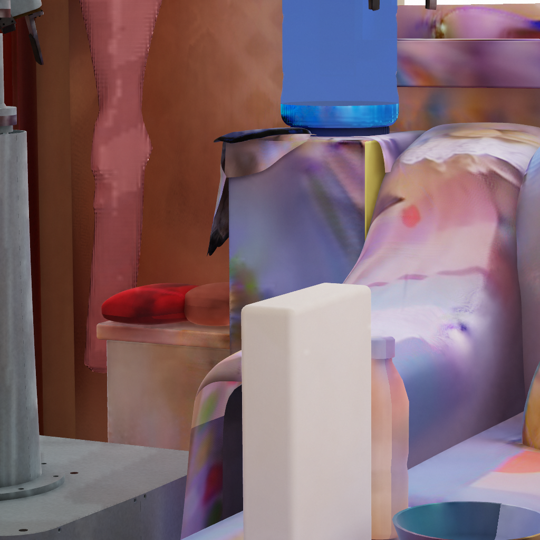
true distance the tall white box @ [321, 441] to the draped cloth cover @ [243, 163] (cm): 142
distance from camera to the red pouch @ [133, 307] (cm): 357
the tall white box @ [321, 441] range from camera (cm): 202
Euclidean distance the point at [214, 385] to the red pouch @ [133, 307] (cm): 72
